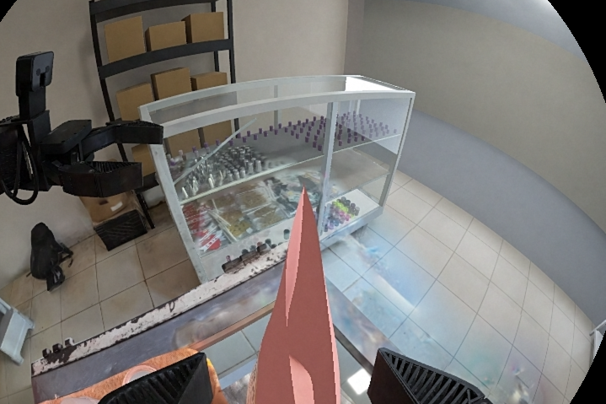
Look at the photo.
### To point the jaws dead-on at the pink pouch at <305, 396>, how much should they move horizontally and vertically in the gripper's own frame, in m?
right: 0.018 meters and down: 0.102 meters

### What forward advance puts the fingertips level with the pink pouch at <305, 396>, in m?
0.079 meters

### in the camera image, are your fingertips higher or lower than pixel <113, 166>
lower

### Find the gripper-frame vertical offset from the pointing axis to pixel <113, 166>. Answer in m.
up: 0.111 meters

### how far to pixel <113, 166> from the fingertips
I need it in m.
0.219 meters

